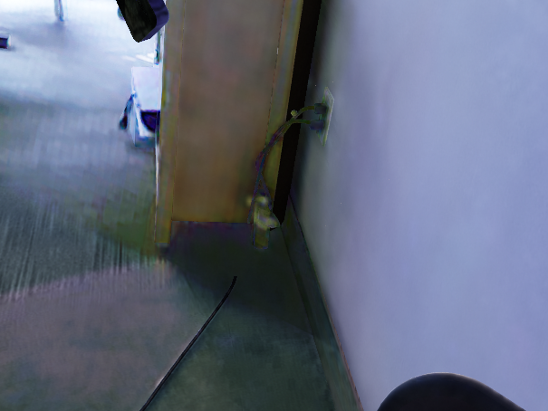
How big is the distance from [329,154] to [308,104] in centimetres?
24.5

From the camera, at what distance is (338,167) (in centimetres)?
159.4

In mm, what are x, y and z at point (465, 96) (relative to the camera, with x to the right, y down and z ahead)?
(255, -146, 1022)

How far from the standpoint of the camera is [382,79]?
52.81 inches

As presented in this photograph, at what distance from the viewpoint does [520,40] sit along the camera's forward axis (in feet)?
2.91

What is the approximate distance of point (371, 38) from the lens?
1.41 m

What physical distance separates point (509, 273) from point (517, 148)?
0.15 m

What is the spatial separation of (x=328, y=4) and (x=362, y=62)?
0.32 meters

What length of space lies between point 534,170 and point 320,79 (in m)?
0.97

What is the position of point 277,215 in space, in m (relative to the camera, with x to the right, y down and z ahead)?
(0.008, 0.029, 2.048)

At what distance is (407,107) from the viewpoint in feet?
4.02

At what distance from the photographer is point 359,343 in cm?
142.3

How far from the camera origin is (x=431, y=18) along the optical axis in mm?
1140

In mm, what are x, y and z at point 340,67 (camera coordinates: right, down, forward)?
(139, -292, 1605)

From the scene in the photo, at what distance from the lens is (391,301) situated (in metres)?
1.26

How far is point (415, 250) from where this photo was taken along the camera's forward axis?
3.846ft
